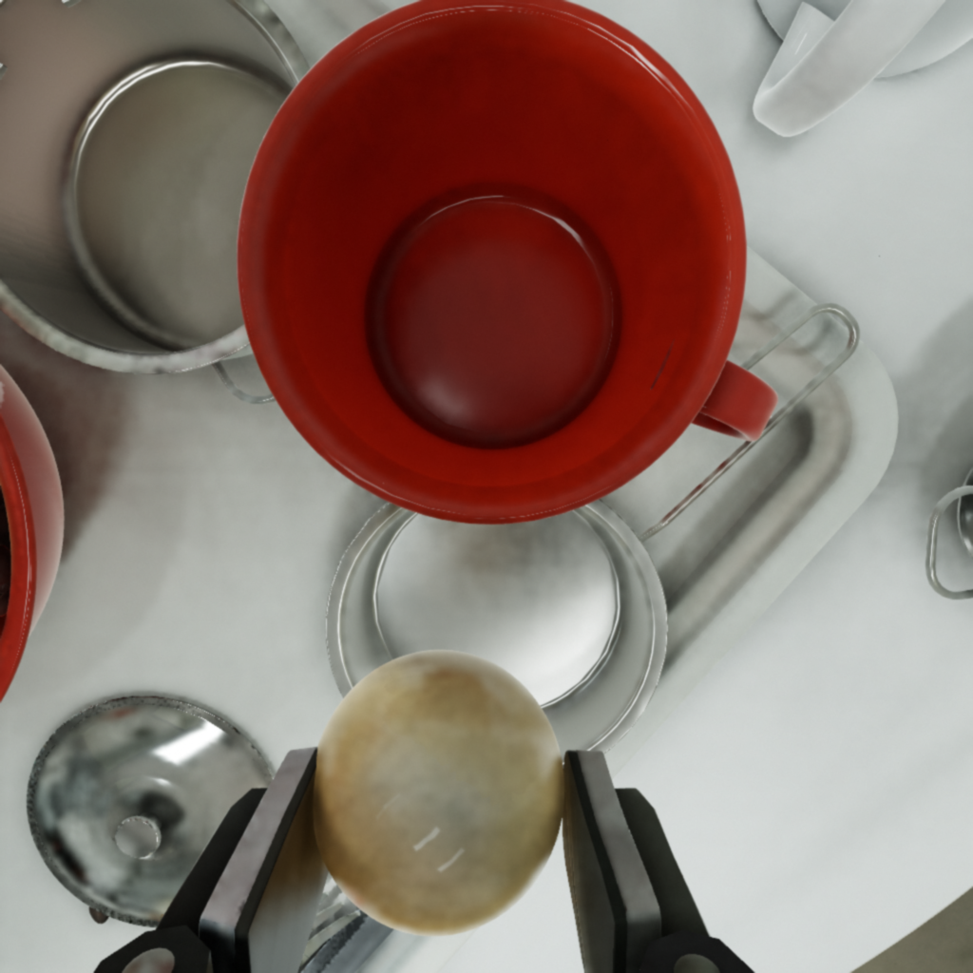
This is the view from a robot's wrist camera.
**is the red mug at (557, 317) on the gripper's right side
[A] Yes
[B] No**
A

**After a 20 cm push forward along its pointing axis, is the end effector still shy of the red mug at (557, 317)?
[A] No
[B] Yes**
A

